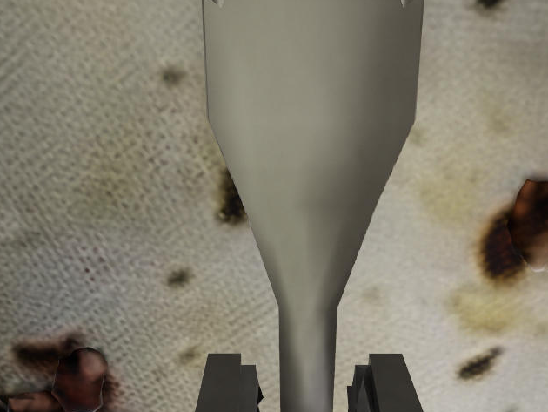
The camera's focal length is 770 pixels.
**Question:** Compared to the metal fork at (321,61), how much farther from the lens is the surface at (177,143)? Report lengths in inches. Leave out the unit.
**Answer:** 3.0

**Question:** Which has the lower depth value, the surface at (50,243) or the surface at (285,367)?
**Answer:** surface at (285,367)

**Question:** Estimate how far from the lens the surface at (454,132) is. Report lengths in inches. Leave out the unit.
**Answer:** 6.3

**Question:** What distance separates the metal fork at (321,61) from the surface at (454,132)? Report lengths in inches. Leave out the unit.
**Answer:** 3.2

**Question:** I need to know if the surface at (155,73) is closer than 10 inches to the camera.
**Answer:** Yep

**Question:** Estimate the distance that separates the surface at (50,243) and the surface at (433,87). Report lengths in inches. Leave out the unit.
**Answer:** 3.6

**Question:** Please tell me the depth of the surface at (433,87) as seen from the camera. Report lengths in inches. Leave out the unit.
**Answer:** 6.1

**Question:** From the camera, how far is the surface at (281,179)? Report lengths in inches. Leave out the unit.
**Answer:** 3.5

